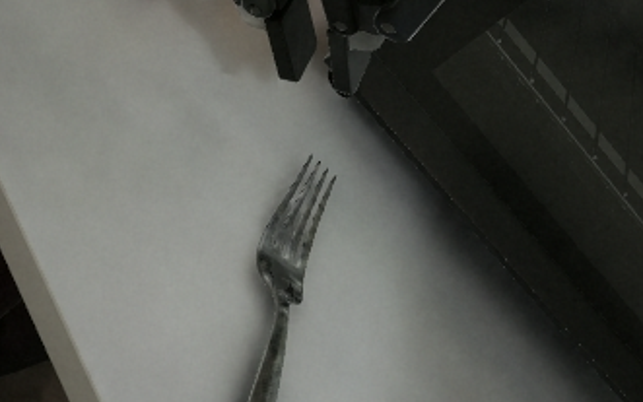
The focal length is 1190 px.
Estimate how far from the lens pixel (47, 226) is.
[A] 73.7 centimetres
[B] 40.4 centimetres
B
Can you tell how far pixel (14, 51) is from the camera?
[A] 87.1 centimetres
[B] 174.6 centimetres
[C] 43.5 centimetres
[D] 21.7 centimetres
C
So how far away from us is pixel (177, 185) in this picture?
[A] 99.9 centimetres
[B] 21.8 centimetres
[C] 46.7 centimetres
C
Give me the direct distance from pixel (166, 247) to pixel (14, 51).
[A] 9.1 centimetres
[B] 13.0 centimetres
A
